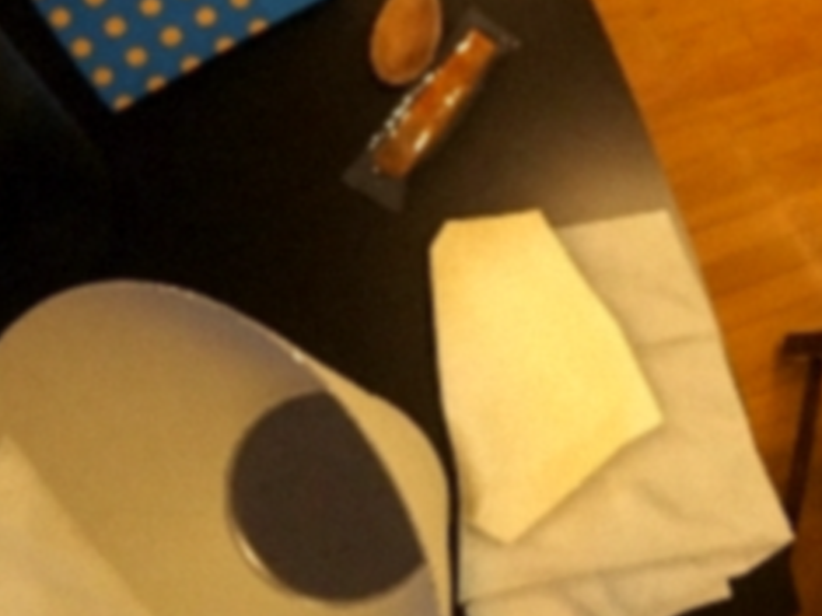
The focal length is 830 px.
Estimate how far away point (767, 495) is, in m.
0.52
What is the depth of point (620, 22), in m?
1.31
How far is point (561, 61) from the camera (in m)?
0.57
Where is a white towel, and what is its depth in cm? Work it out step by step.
Location: (648, 495)
Edges: (458, 473), (730, 374)
Apparent size = √((730 - 458)² + (473 - 374)²) = 289 px
Real size ≈ 19.5 cm
Depth = focal length × real size / apparent size = 830 × 19.5 / 289 = 56.0 cm
